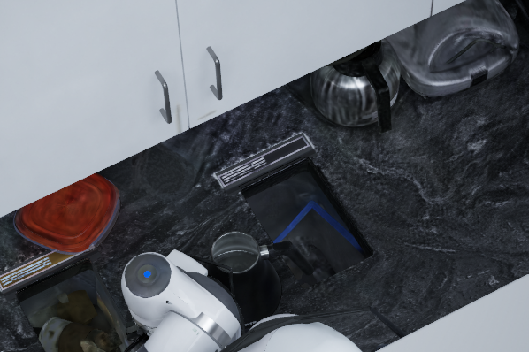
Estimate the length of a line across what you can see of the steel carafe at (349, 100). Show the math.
True size ≈ 16.0 cm
Edge pixels: (321, 114), (399, 78)
Size in the image = √((399 - 321)² + (114 - 78)²) = 86 px
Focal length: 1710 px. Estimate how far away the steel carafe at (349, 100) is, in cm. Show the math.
Distance = focal length · true size / size in the image = 1710 · 16.0 / 86 = 318.1 cm
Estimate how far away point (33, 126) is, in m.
2.400
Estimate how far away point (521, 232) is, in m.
2.996
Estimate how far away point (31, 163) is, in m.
2.467
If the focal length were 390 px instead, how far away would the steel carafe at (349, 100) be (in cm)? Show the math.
Distance = focal length · true size / size in the image = 390 · 16.0 / 86 = 72.6 cm
